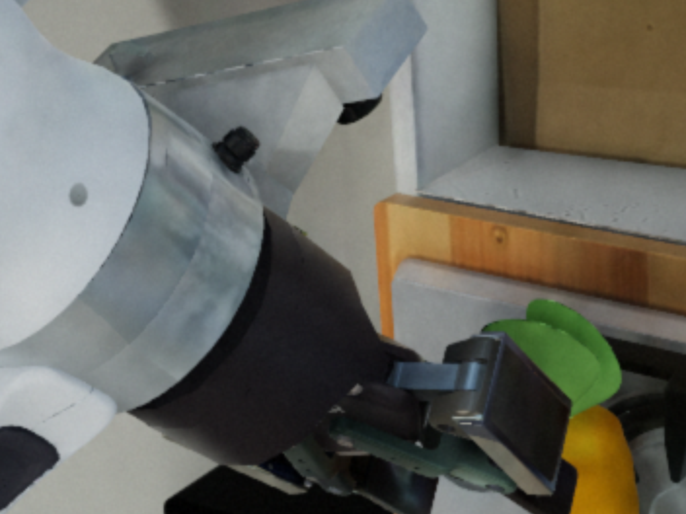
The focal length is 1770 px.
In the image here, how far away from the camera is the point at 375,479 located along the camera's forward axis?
2.086 ft

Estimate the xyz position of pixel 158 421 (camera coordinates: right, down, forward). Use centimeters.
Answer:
(-5.4, 4.8, 52.5)

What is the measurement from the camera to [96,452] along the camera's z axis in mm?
1832

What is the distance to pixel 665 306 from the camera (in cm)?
66.7

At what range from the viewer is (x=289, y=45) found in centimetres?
53.3

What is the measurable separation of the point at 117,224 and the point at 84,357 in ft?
0.131

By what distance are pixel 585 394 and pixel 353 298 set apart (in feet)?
0.435

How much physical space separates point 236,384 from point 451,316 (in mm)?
216

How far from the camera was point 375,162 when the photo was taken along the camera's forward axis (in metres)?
1.478

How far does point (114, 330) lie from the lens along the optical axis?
0.475 m

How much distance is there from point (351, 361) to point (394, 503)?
0.125m

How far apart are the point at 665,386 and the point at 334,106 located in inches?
7.40

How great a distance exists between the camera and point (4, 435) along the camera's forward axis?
495mm

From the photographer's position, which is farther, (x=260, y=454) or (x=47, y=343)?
(x=260, y=454)

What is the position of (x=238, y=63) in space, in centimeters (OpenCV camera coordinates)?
(-3.1, -5.9, 54.2)

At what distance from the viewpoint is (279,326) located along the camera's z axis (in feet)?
1.679

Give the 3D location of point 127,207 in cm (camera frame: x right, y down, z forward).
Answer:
(-5.5, -1.3, 46.5)

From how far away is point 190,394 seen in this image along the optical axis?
1.669ft

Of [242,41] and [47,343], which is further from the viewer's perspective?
[242,41]

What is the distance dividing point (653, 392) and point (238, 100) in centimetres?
21.5
